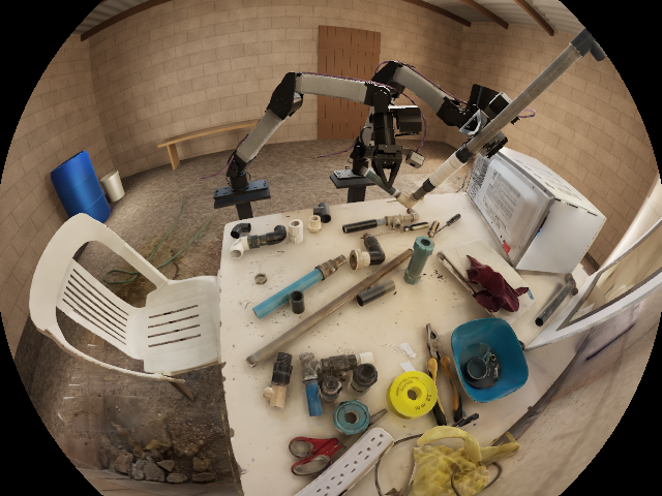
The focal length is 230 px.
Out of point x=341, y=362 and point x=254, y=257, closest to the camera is point x=341, y=362.
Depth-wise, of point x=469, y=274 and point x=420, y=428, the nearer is point x=420, y=428.
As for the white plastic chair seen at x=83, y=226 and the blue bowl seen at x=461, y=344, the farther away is the white plastic chair.
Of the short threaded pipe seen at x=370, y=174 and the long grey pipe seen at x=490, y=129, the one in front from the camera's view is the long grey pipe.
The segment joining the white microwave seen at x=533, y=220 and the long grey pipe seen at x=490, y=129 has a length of 13 inches.
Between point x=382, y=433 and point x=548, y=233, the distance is 24 inches.
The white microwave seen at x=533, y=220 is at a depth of 17 inches.
